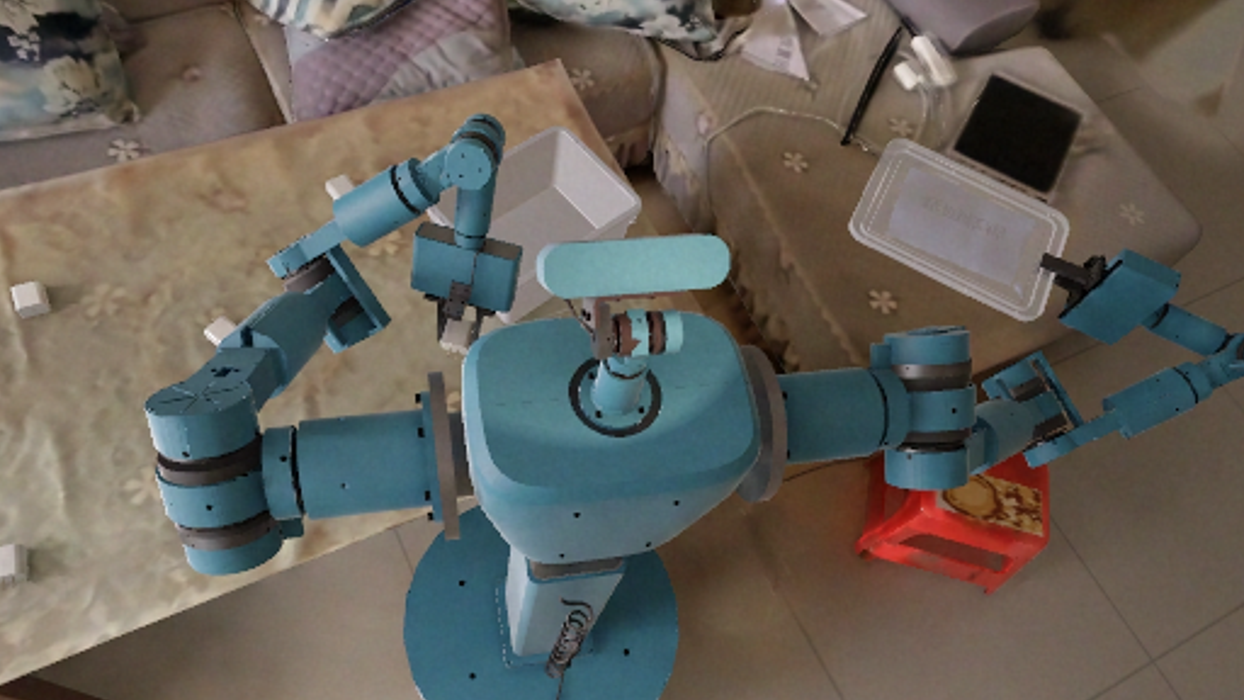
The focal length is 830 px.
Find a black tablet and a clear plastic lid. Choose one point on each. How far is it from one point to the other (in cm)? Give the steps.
Black tablet: pixel (994, 142), depth ≈ 221.4 cm
Clear plastic lid: pixel (963, 232), depth ≈ 125.9 cm
Difference across the image ≈ 69.2 cm
Depth difference = 221.4 - 125.9 = 95.5 cm
Straight-line distance = √(difference across the image² + depth difference²) = √(69.2² + 95.5²) = 117.9 cm
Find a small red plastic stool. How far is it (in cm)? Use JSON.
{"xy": [994, 506], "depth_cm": 193.2}
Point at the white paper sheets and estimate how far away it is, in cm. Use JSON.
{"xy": [773, 37], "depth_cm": 226.3}
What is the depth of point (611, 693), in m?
1.643
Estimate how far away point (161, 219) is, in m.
1.416
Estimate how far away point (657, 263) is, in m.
0.678
